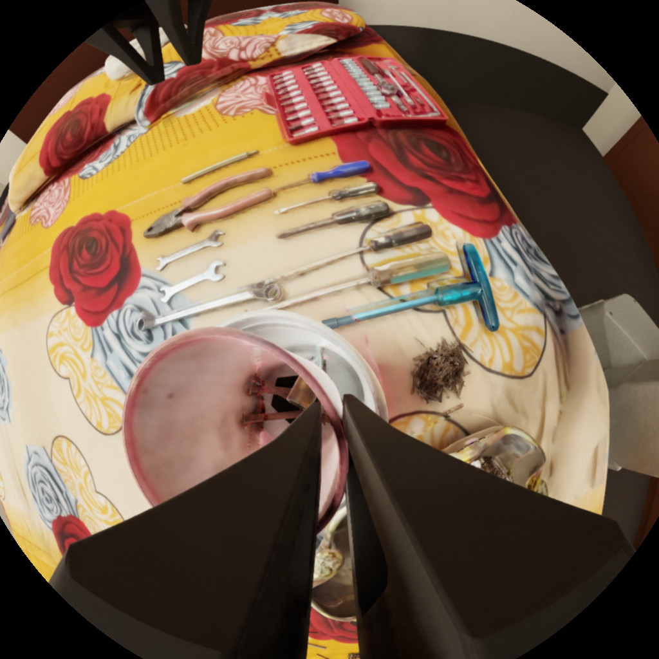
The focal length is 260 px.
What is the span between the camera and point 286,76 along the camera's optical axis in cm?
31.4

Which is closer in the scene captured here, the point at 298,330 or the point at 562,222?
the point at 298,330

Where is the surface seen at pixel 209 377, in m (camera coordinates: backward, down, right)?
(-0.109, 0.022, -0.055)

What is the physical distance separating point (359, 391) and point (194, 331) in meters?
0.14

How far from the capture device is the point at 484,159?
857mm

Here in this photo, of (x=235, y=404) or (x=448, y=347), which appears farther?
(x=448, y=347)

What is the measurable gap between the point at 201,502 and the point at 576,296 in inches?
49.96

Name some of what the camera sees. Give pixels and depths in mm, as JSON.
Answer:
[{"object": "dark handled long screwdriver", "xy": [413, 233], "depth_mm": 270}, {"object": "pliers", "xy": [170, 223], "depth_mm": 305}, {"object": "red socket set case", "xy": [323, 109], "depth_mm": 304}, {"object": "blue handled screwdriver", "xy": [352, 171], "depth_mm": 286}, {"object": "large long screwdriver", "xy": [391, 275], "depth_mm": 263}]

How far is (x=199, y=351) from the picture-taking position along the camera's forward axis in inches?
3.34

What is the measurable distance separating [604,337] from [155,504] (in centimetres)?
82.6

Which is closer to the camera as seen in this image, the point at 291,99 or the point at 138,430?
the point at 138,430

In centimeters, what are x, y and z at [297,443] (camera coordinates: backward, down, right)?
(-4.5, 2.1, -0.6)

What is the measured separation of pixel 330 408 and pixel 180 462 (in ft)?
0.24

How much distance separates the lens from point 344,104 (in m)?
0.29

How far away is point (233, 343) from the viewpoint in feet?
0.28

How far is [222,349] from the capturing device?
0.306 feet

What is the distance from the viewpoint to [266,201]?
30.1cm

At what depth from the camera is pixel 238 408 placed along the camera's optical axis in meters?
0.15
